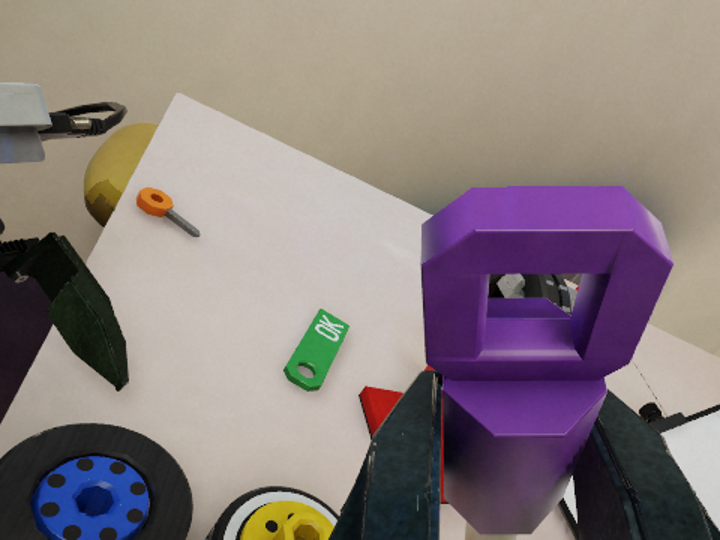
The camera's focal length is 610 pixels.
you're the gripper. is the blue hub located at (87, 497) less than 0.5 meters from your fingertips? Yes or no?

Yes.

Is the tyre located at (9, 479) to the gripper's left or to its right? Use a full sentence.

With the gripper as reference, the tyre located at (9, 479) sits to the left.

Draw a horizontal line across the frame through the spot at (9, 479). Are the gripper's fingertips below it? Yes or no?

No.

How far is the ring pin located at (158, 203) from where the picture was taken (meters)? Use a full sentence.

The camera is separated from the ring pin located at (158, 203) by 0.439 meters.

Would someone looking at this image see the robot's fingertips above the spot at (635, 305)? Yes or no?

No.

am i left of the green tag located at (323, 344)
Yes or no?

No.

